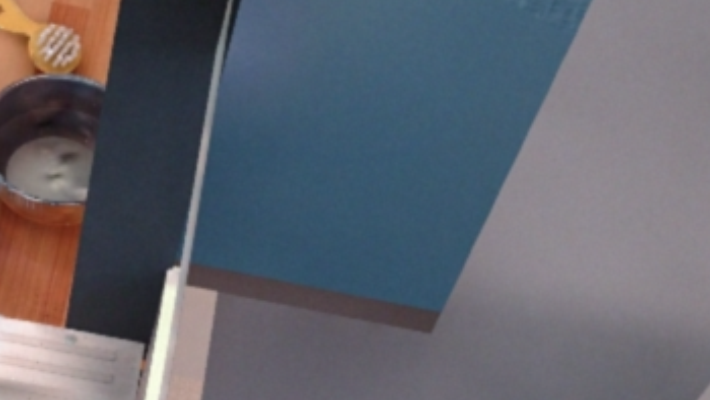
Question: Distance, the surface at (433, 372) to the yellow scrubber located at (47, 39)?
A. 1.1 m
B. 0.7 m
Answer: B

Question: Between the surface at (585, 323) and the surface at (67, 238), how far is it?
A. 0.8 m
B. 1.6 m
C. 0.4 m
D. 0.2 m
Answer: A

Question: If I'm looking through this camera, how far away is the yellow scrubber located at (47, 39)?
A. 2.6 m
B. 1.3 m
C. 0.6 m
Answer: B

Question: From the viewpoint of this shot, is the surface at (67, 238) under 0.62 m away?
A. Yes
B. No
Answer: B

